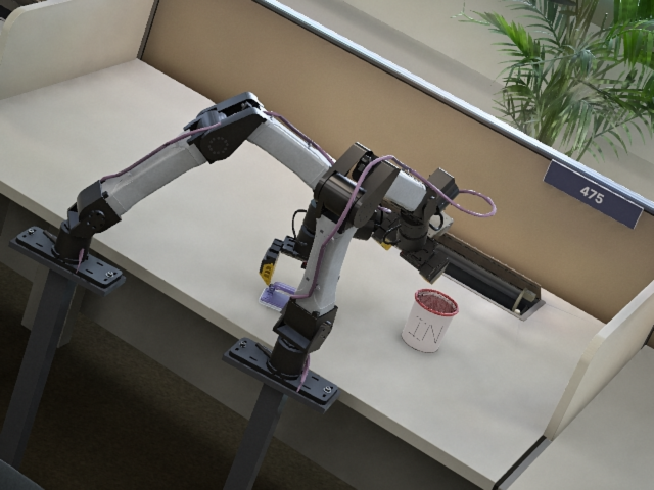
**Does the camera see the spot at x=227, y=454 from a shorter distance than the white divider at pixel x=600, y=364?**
no

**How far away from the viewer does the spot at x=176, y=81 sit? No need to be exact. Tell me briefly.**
It's roughly 3.9 m from the lens.

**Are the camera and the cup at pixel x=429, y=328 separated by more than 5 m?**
no

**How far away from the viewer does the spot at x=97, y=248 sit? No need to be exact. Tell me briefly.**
I'd estimate 3.1 m.

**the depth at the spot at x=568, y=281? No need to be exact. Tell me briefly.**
3.6 m from the camera.

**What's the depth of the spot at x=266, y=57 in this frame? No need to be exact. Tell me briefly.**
Close to 3.8 m.

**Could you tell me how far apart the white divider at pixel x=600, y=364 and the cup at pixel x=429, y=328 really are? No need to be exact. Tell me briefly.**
Estimated: 0.3 m.

